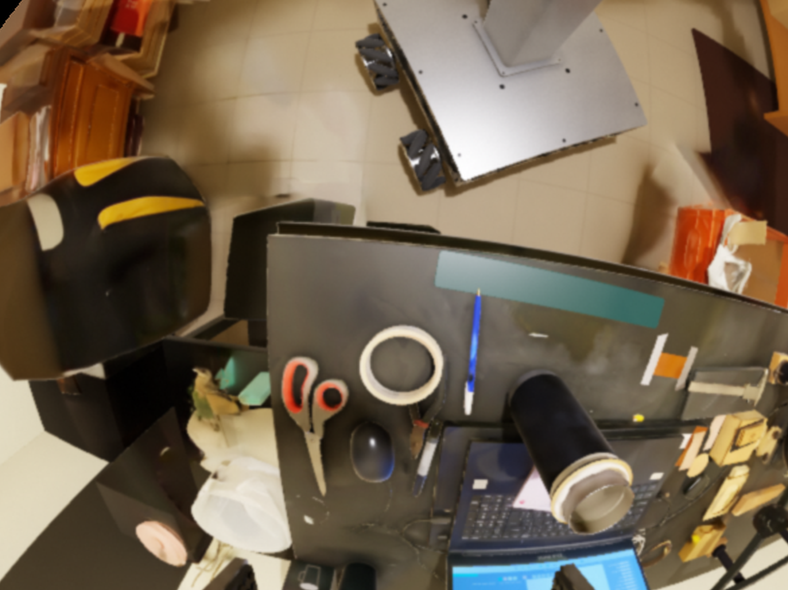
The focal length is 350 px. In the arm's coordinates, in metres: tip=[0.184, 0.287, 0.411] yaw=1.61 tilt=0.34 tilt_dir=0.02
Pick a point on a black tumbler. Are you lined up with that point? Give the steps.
Black tumbler: at (555, 422)
Going straight down, the gripper lands at: (416, 316)
Error right in the image ≈ 0.137 m
Error up in the image ≈ -0.073 m
Image right, in the arm's axes = (cos(yaw), sin(yaw)) = (cos(1.61), sin(1.61)) = (-0.039, 0.999)
Image up, in the arm's axes = (-sin(yaw), cos(yaw)) = (-0.999, -0.039)
Move = error right × image right + error up × image up = 0.137 × (-0.039, 0.999) + (-0.073) × (-0.999, -0.039) = (0.068, 0.140) m
New position = tip + move = (0.184, 0.287) + (0.068, 0.140) = (0.252, 0.427) m
Length of the move = √(0.068² + 0.140²) = 0.156 m
Lined up (within 0.02 m)? 0.156 ≥ 0.02, so no
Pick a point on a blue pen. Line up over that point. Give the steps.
Blue pen: at (477, 313)
Going straight down, the gripper lands at: (416, 316)
Error right in the image ≈ 0.070 m
Error up in the image ≈ 0.006 m
Image right, in the arm's axes = (cos(yaw), sin(yaw)) = (cos(1.61), sin(1.61)) = (-0.039, 0.999)
Image up, in the arm's axes = (-sin(yaw), cos(yaw)) = (-0.999, -0.039)
Move = error right × image right + error up × image up = 0.070 × (-0.039, 0.999) + 0.006 × (-0.999, -0.039) = (-0.009, 0.070) m
New position = tip + move = (0.184, 0.287) + (-0.009, 0.070) = (0.175, 0.357) m
Length of the move = √((-0.009)² + 0.070²) = 0.071 m
Lined up already (within 0.02 m)? 0.071 ≥ 0.02, so no
